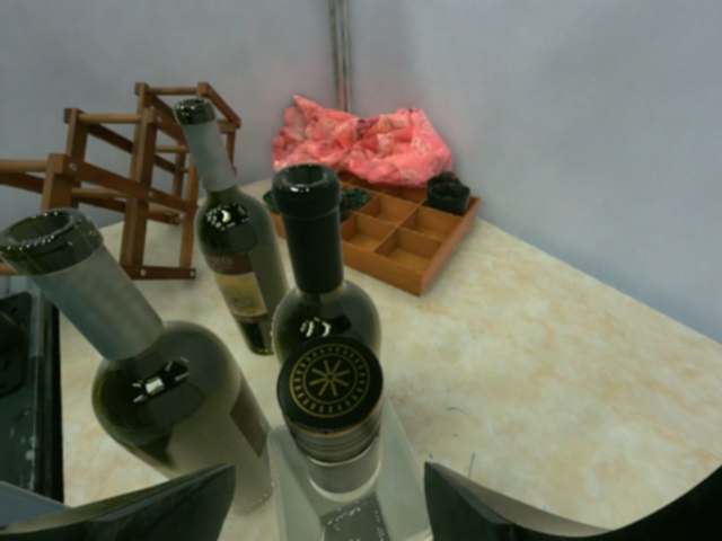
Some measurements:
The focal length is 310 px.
Input: What is the distance between the camera and point (283, 131)?
Output: Around 0.765 m.
Input: Given the crumpled pink sheet at pixel (398, 145) and the dark green wine bottle at pixel (252, 268), return the one farther from the camera.
Output: The crumpled pink sheet.
Input: Tell me how far it is between point (283, 131) and the brown wooden wine rack at pixel (64, 196).
Output: Around 0.534 m.
